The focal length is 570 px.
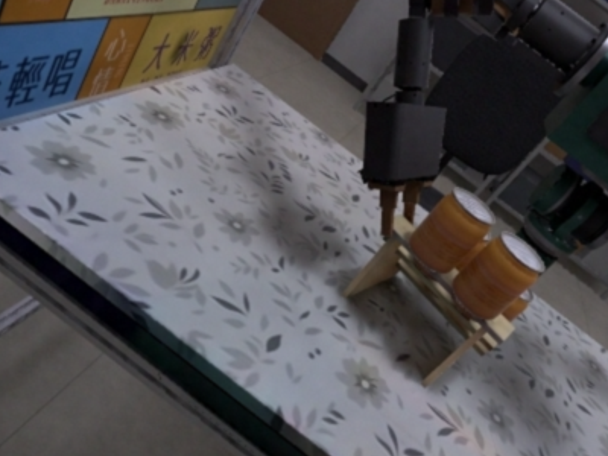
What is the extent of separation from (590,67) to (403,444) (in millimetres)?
756

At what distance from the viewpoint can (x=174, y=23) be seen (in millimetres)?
961

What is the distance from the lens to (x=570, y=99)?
1.120m

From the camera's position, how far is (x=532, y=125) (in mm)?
1996

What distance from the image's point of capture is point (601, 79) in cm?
101.3

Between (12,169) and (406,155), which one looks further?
(406,155)

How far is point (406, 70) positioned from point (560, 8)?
0.537 metres

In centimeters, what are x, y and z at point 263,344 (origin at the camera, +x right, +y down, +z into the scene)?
(-4.4, 12.6, 61.9)

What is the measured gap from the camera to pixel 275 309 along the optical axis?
67.4 cm

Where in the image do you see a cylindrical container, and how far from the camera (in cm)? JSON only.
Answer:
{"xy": [490, 291], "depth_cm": 63.3}

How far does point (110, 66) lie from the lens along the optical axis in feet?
2.871

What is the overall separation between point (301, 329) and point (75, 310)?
0.249m

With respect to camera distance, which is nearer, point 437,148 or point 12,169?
point 12,169

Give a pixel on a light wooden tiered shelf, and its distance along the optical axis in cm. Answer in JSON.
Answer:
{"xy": [392, 260], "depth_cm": 79.9}

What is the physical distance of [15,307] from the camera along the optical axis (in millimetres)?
1181

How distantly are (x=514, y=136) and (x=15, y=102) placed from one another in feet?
5.577

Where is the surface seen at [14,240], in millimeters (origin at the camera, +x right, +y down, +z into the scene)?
(-297, 13, 590)

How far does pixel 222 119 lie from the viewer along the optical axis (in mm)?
967

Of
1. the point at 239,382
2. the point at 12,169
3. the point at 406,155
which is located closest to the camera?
the point at 239,382
